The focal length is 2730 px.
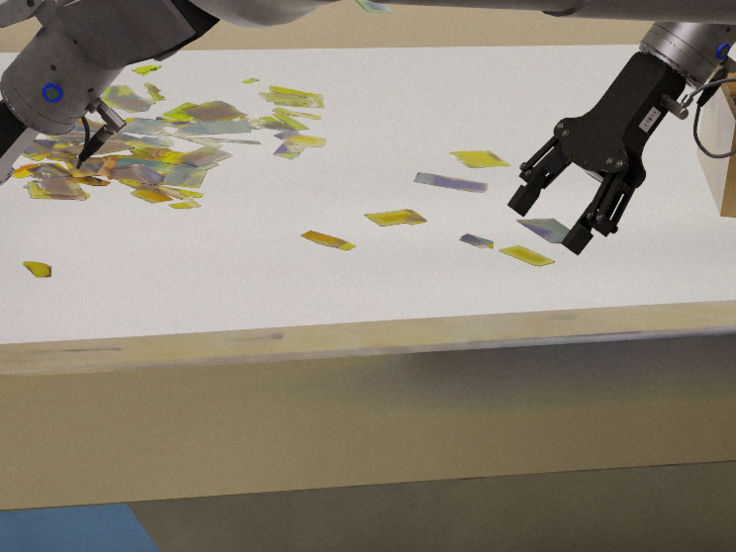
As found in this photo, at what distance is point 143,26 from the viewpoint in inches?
62.54

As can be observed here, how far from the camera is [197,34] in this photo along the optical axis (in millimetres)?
1565

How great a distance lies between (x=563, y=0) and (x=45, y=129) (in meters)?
0.420

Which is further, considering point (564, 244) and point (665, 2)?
point (564, 244)

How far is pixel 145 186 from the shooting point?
6.611ft

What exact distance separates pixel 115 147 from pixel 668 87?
42.0 cm

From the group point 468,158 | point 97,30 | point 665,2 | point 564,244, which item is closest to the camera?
point 665,2

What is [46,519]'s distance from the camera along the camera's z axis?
6.445 ft

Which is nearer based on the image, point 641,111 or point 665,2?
point 665,2

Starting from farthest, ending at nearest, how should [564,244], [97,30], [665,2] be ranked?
[564,244] > [97,30] > [665,2]

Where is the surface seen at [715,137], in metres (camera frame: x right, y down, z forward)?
(0.274, -0.110, 2.152)

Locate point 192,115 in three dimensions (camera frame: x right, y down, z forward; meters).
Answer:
(-0.140, -0.128, 2.177)

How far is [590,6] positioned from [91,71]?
37.9 centimetres

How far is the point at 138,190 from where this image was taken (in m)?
2.005

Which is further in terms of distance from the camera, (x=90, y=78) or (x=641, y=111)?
(x=641, y=111)

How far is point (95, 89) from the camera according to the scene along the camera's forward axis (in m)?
1.745

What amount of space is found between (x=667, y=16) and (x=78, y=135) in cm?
68.3

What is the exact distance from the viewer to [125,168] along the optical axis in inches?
80.28

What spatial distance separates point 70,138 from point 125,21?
0.494 metres

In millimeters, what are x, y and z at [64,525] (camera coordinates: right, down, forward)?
(-218, 179, 1959)

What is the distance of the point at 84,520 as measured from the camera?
1.969 m

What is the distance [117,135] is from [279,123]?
0.144m

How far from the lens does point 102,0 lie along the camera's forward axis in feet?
5.274
